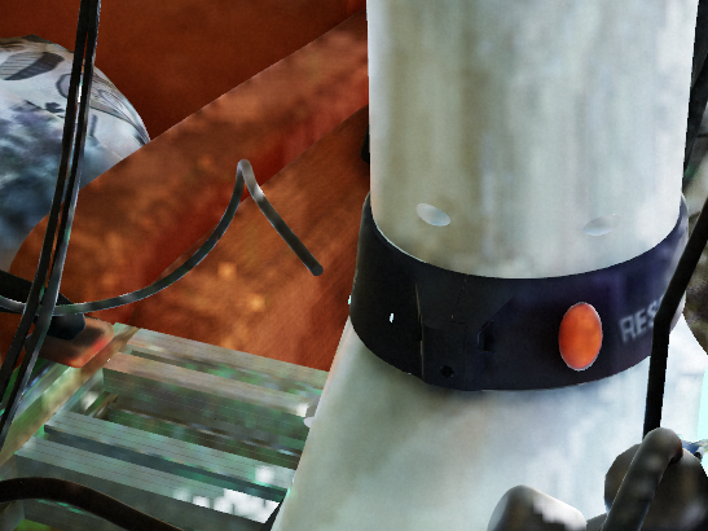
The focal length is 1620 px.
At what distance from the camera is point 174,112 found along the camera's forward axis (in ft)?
5.154

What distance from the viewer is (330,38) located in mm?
1418

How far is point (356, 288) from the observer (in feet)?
1.895

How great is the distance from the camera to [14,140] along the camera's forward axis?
1.324 m

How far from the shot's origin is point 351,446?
1.815ft

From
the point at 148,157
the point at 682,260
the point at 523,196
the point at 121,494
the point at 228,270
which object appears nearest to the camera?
the point at 682,260

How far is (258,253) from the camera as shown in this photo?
3.418 feet

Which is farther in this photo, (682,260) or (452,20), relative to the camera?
(452,20)

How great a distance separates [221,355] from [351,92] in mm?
590

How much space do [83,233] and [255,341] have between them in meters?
0.154

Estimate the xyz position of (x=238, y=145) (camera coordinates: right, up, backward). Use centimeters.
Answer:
(-8.5, 8.8, -119.1)

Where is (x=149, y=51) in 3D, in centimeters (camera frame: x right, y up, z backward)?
(-19.7, 20.7, -156.5)

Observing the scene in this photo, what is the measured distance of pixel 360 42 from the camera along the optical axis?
1409 mm

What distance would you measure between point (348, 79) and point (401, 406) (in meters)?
0.809

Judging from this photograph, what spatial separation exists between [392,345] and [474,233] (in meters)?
0.051

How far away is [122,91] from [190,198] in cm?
48.8

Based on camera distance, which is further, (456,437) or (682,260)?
(456,437)

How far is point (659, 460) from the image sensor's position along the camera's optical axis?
372 millimetres

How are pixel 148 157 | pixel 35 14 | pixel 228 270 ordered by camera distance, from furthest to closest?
pixel 35 14 > pixel 148 157 > pixel 228 270

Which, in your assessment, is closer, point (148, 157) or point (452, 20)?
point (452, 20)

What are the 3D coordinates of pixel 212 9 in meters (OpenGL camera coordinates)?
(-0.133, 0.241, -1.531)

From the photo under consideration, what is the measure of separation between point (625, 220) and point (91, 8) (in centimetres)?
21.4

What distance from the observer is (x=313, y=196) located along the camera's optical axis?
1.111m
